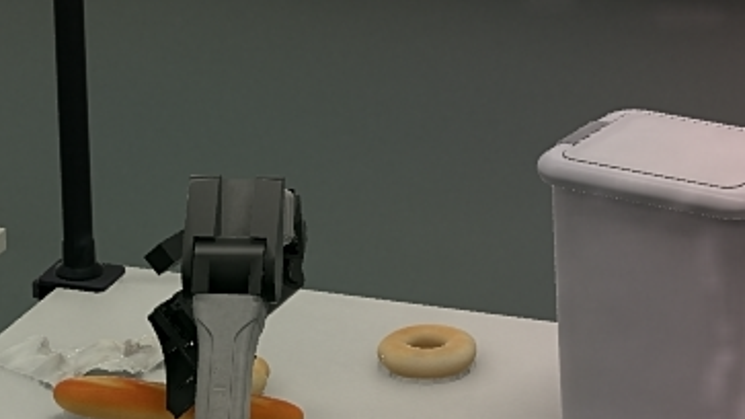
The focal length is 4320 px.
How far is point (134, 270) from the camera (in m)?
4.980
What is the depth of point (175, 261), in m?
4.402
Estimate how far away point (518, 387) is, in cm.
461.8
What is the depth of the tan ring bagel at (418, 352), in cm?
462.9
